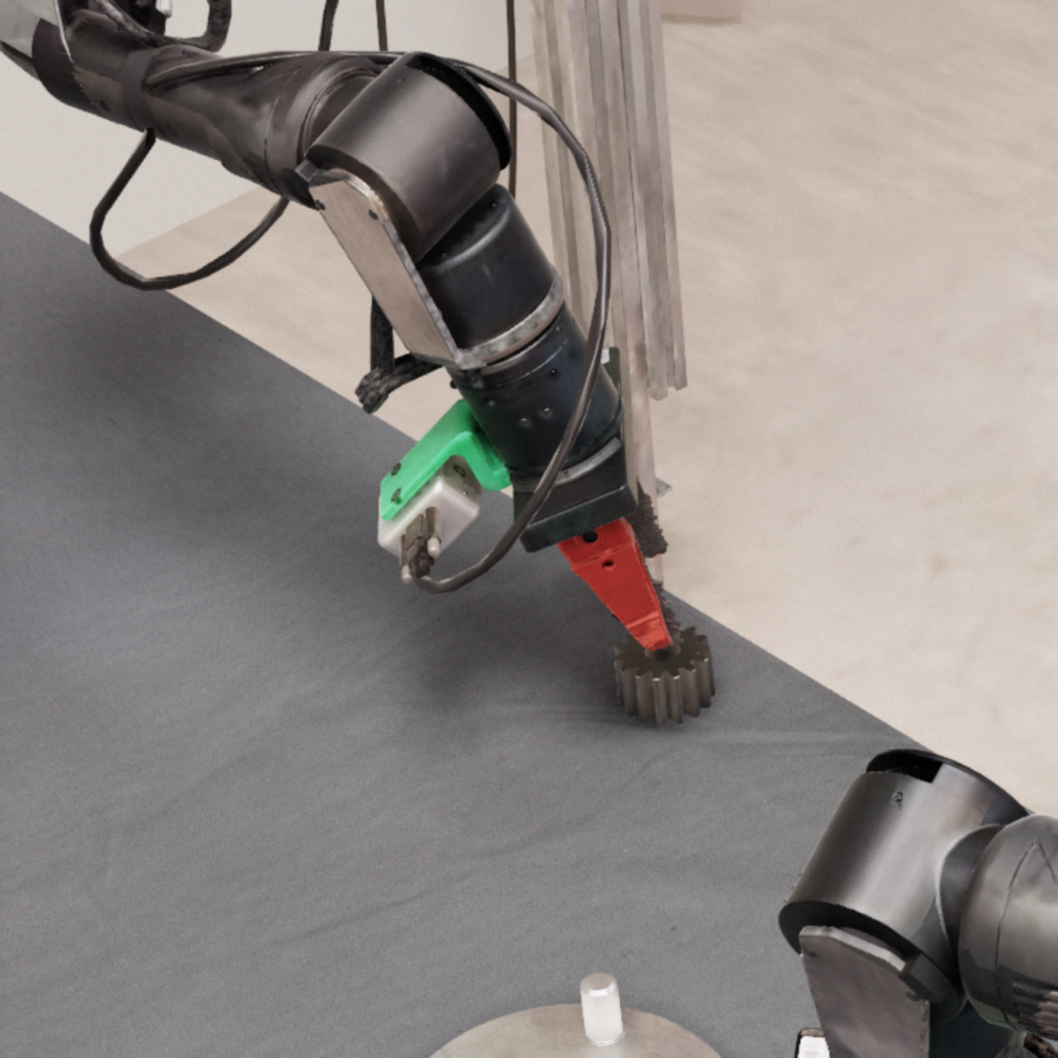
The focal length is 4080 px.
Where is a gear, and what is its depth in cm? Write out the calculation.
Location: (679, 679)
Edges: (616, 679), (713, 669)
Span in the image = √((713 − 616)² + (679 − 669)²) = 98 px
Actual span ≈ 4.3 cm
Depth = focal length × actual span / span in the image = 4080 × 4.3 / 98 = 179.0 cm
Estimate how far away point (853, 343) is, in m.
3.663
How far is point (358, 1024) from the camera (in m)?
1.633
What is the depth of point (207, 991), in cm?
165.8
